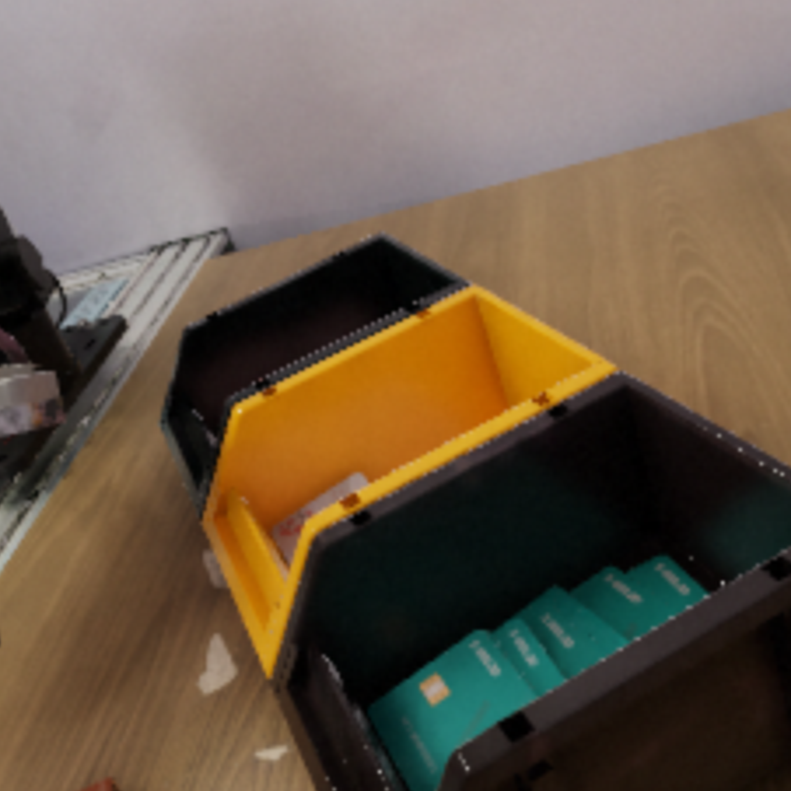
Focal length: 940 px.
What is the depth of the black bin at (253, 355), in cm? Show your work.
True size ≈ 18.5 cm
Edge pixels: (168, 446), (402, 242)
Apparent size = √((402 − 168)² + (446 − 242)²) = 310 px
Depth = focal length × true size / apparent size = 940 × 18.5 / 310 = 56.1 cm
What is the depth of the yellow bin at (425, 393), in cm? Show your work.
True size ≈ 18.5 cm
Edge pixels: (220, 569), (517, 308)
Apparent size = √((517 − 220)² + (569 − 308)²) = 395 px
Depth = focal length × true size / apparent size = 940 × 18.5 / 395 = 44.0 cm
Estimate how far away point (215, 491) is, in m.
0.467
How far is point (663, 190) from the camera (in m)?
0.691
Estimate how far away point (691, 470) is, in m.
0.348
